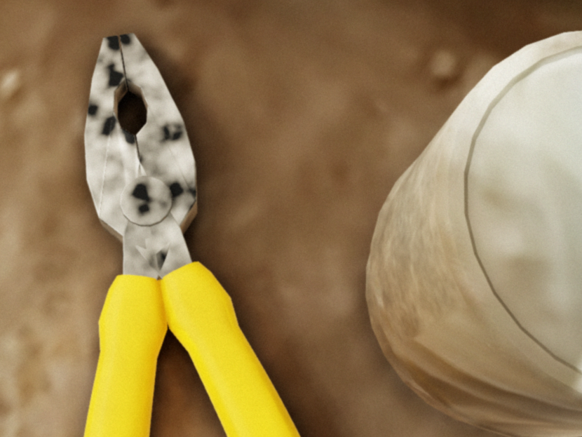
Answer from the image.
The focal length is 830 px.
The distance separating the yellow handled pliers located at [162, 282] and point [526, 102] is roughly 9 centimetres.
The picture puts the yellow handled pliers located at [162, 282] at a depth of 20 centimetres.
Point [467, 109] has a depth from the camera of 15 centimetres.
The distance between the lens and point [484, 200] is 14 centimetres.
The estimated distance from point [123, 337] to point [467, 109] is 9 centimetres.
